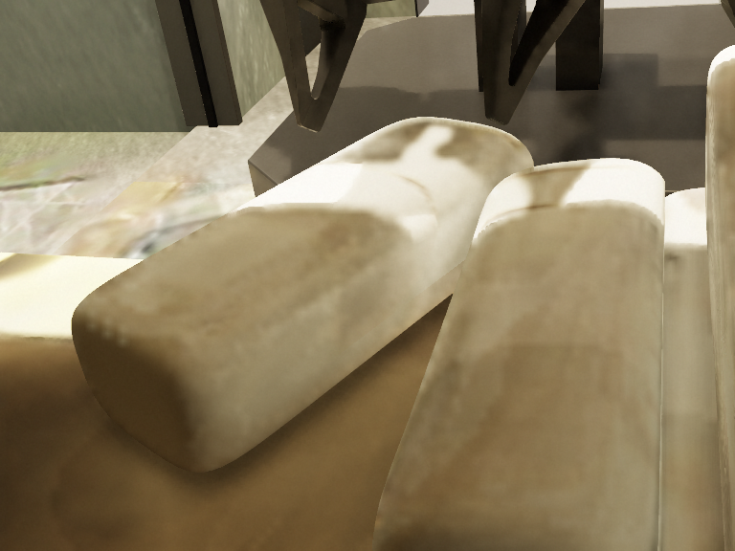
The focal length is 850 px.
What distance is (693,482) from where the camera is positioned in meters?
0.23

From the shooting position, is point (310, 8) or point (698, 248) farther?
point (310, 8)

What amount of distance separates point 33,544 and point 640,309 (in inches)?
9.13

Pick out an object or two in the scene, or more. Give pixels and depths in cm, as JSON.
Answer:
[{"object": "rolled towel", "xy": [243, 331], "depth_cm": 30.7}]

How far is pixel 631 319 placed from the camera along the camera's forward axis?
0.27m

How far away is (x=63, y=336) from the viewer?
0.43 meters

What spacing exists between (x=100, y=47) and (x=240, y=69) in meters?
0.30

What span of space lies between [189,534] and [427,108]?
798 mm

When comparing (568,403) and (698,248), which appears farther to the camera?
(698,248)

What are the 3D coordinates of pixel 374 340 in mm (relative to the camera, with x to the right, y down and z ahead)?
(3, 27, 358)

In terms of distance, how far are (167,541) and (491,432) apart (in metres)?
0.14

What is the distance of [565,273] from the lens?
29.3cm

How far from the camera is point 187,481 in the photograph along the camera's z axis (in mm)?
332

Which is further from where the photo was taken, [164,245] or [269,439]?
[164,245]

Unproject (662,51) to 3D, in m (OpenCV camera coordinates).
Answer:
(0.383, -0.291, 1.106)

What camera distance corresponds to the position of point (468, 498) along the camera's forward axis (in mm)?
215

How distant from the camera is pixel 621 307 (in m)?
0.27

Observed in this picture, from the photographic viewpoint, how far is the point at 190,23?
5.453 feet
